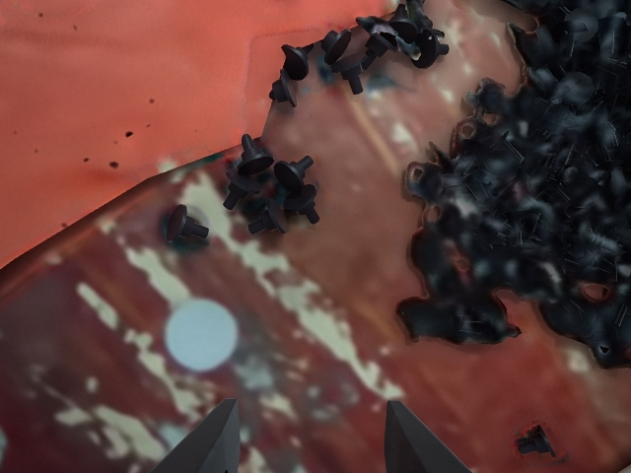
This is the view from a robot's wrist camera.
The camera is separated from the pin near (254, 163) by 17cm.
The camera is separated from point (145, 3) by 15cm.
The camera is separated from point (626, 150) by 21cm.
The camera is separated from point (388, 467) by 10cm.
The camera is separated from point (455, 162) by 19cm.
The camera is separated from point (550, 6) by 19cm.
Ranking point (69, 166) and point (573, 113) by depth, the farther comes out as point (573, 113).
